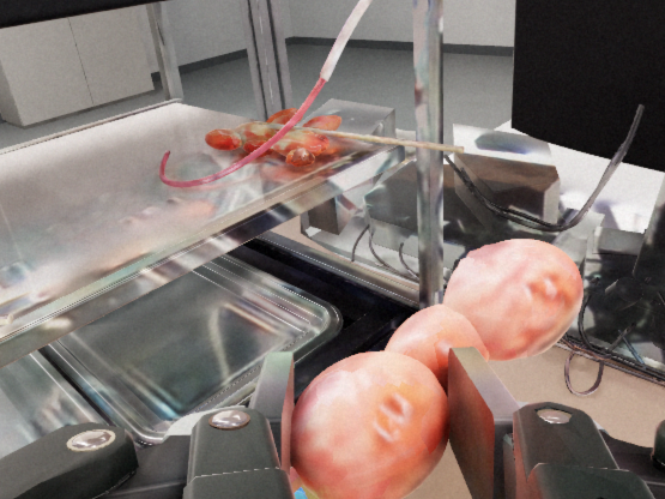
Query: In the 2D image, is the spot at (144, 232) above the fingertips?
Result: Yes.
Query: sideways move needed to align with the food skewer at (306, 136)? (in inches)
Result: Left by 1.1 inches.
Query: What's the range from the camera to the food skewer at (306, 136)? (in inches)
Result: 16.1 inches.
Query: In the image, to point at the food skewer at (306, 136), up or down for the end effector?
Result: Up.
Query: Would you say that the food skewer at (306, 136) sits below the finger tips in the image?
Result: No.
